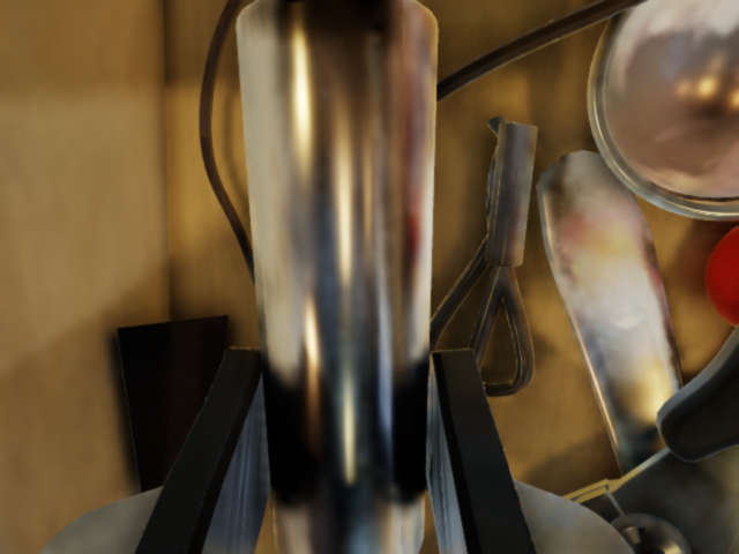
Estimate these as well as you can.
**Question:** For this image, determine the depth of the dark cord at (594, 15).
**Answer:** 0.068 m

**Question:** How much more depth does pixel (500, 89) have than pixel (661, 206)?
**Answer:** 0.025 m

**Question:** What's the 3D distance the dark cord at (594, 15) to the small dark utensil at (494, 253)?
**Answer:** 0.043 m

**Question:** Could you check which is nearer to the camera, the small dark utensil at (494, 253) or pixel (373, 428)?
**Answer:** pixel (373, 428)

